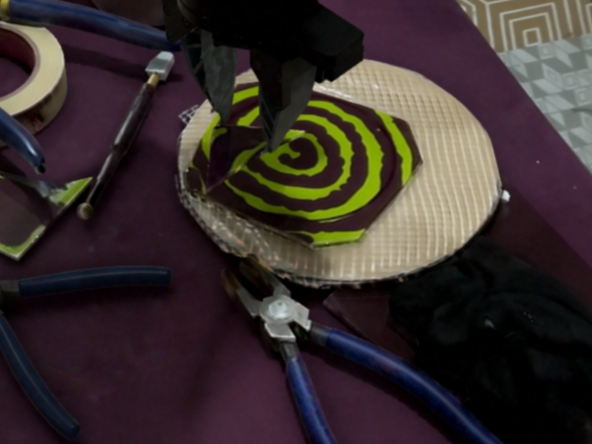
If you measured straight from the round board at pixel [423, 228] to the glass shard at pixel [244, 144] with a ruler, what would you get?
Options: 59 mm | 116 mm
116 mm
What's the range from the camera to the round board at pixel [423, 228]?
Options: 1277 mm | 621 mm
621 mm
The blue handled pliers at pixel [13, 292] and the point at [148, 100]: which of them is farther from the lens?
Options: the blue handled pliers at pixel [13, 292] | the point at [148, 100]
the point at [148, 100]
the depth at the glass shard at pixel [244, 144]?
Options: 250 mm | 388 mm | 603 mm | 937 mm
603 mm
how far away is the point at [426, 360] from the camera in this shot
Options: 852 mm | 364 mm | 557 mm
557 mm
